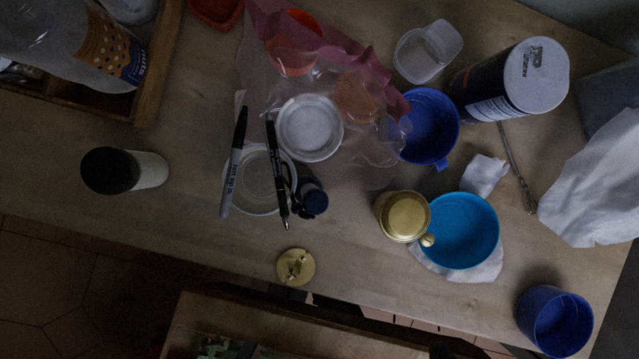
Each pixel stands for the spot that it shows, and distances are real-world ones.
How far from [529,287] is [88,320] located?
1.598 m

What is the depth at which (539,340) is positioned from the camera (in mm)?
500

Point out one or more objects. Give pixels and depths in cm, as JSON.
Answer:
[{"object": "white lid", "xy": [305, 131], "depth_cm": 44.8}, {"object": "small clear cup", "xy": [417, 55], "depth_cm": 40.2}]

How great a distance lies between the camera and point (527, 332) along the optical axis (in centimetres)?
47.3

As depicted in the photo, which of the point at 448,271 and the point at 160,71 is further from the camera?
the point at 448,271

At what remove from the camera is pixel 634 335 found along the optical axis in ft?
2.080

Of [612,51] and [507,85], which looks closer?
[507,85]

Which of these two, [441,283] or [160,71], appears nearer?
[160,71]

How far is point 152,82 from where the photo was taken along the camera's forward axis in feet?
1.296

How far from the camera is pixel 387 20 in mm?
453

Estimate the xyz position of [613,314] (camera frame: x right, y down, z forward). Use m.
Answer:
(0.695, 0.320, 0.684)

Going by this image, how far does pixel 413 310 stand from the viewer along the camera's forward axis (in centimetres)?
48.8

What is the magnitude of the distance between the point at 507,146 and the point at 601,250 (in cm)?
26.8

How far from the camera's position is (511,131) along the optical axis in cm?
48.4

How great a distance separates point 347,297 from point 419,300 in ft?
0.399

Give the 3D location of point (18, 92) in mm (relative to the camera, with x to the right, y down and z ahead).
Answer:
(-339, -98, 364)

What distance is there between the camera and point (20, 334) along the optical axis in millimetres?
1287

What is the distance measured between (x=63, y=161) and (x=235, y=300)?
316 mm
